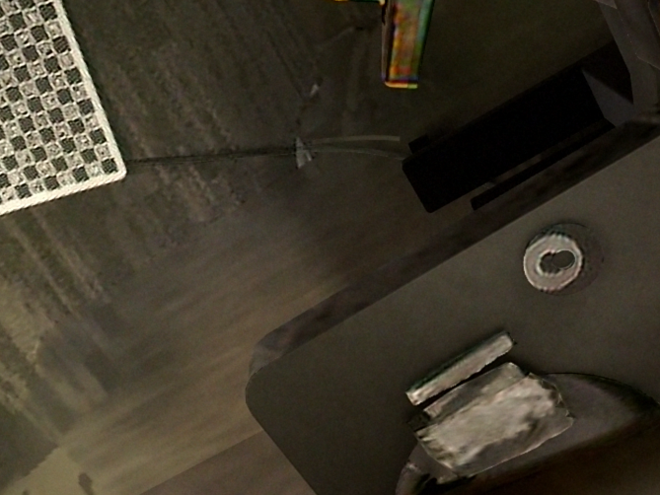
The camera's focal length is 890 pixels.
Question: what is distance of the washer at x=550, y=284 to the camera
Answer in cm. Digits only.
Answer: 28.4

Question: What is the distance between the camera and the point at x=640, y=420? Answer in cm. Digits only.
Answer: 30.3

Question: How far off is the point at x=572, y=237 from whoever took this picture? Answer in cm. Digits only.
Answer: 27.8

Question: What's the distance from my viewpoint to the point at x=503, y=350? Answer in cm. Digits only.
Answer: 28.9

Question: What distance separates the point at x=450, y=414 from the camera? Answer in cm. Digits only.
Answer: 29.3

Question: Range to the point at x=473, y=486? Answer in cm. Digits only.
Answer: 31.1

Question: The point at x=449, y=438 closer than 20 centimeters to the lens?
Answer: no

